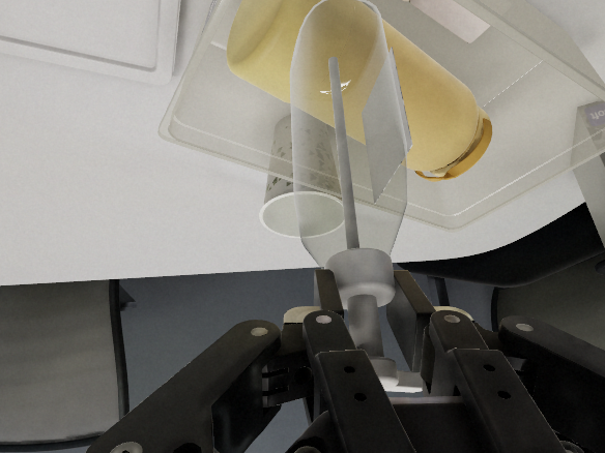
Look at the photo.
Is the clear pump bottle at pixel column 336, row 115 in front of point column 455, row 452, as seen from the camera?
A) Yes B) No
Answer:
B
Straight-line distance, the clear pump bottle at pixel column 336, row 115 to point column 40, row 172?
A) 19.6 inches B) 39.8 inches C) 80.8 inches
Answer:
A
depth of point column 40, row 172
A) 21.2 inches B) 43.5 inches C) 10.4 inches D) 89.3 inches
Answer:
A
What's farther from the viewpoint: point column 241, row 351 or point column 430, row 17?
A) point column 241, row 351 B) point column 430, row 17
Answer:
B
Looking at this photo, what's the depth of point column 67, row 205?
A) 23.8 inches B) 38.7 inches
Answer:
A
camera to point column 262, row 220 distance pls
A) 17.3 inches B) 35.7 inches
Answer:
A
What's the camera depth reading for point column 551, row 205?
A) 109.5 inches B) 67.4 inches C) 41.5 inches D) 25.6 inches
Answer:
D
